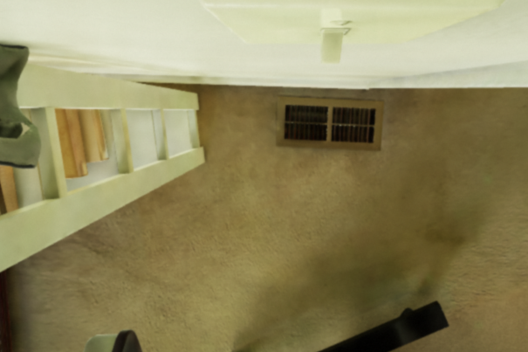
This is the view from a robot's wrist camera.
| pixel (x=485, y=8) sideways correction | 3.7 cm to the right. |
| the light switch toggle near (x=334, y=39) offset from the gripper tips along pointing direction | 10.5 cm. |
| pixel (x=225, y=31) along-axis offset from the fingertips | 17.1 cm. |
| pixel (x=225, y=31) left or right of hand | Left. |
| pixel (x=485, y=8) depth from viewpoint | 12.9 cm. |
